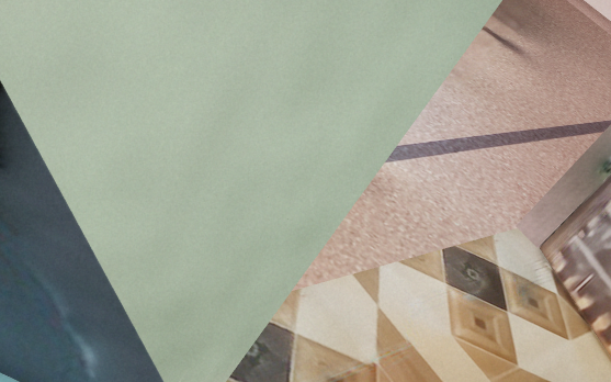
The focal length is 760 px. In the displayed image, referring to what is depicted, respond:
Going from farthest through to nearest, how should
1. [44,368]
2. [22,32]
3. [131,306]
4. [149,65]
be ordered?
[131,306] → [149,65] → [22,32] → [44,368]

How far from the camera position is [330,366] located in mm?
1145

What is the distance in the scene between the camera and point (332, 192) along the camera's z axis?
734 mm

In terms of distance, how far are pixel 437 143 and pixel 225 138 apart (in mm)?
1392

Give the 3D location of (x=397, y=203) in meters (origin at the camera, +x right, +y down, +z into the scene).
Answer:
(0.185, 0.027, 1.597)

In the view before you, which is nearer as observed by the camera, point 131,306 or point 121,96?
point 121,96

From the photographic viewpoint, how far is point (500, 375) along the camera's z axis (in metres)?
1.332

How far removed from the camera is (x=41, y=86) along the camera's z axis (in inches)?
15.91

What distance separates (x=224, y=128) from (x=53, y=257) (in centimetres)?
34.4

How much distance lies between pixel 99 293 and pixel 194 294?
20.37 inches

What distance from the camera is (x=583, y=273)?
163.2 cm

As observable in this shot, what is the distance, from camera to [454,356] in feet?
4.299

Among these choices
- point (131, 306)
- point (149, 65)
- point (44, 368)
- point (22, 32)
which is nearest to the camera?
point (44, 368)

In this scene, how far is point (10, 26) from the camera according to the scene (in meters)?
0.364

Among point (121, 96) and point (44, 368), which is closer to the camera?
point (44, 368)

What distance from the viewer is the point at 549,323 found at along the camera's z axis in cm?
153.1

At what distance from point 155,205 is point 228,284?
205 mm

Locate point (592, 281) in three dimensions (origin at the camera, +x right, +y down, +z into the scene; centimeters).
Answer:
(57.2, 18.4, 160.9)

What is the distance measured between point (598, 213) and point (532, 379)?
430mm

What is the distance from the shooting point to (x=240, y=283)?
0.761 meters

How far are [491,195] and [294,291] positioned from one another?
2.472ft

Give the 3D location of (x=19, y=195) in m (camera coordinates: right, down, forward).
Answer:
(-0.085, 0.001, 0.217)

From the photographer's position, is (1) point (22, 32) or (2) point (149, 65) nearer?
(1) point (22, 32)
